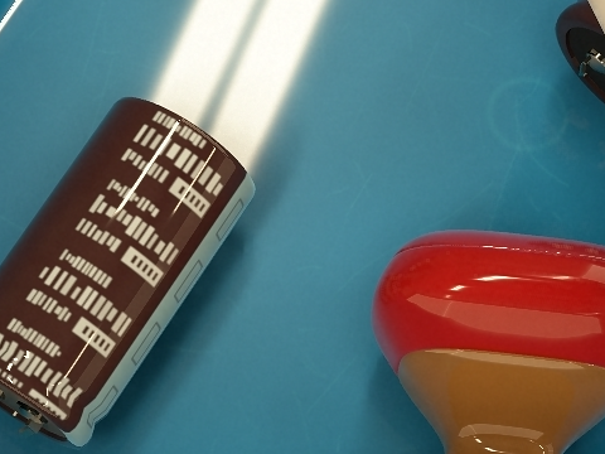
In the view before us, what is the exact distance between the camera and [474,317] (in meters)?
0.399

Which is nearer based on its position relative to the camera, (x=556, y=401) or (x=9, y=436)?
(x=556, y=401)

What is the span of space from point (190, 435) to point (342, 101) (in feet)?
0.248

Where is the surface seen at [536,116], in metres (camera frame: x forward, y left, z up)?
(0.458, -0.047, 0.022)

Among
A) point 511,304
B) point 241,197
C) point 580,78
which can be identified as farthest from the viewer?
point 580,78

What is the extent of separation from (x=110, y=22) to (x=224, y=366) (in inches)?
3.03

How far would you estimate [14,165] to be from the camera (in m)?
0.454

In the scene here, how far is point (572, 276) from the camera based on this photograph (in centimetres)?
39.8

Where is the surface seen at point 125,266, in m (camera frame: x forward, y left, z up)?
(0.414, 0.033, -0.007)

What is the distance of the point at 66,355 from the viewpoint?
40.8cm

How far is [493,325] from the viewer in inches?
15.74

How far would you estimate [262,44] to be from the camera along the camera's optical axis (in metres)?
0.462

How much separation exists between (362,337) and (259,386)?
0.89 inches

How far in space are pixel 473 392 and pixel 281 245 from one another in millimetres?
58

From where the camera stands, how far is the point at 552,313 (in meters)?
0.397

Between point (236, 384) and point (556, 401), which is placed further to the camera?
point (236, 384)

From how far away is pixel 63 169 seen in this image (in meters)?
0.453
